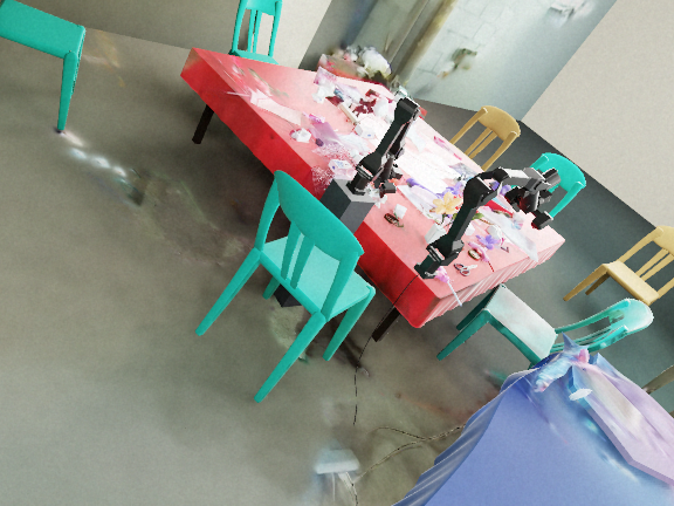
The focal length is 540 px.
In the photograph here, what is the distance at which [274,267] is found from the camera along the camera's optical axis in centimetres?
187.0

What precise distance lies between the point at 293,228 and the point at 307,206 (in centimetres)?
13.7

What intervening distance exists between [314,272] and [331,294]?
277 millimetres

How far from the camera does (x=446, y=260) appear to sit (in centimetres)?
185.0

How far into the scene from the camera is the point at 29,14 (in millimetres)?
2416

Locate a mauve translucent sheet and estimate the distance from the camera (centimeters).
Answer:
[328, 137], 266.7 centimeters

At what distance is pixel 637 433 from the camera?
1648 mm

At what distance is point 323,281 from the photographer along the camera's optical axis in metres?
1.958

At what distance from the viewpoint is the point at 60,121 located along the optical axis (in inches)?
98.50

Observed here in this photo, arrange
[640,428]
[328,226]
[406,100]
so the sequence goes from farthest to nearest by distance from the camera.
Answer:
[406,100]
[640,428]
[328,226]

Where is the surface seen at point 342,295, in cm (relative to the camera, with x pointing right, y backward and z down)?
(1.8, -194.7, 15.5)

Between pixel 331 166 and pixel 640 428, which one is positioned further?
pixel 331 166

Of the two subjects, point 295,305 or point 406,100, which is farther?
point 295,305

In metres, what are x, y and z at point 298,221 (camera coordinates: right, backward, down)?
(-0.115, -1.609, -0.093)

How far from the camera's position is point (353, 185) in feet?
6.958

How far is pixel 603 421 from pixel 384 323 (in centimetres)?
107.0

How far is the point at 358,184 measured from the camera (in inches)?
83.24

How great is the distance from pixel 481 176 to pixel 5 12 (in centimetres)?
219.9
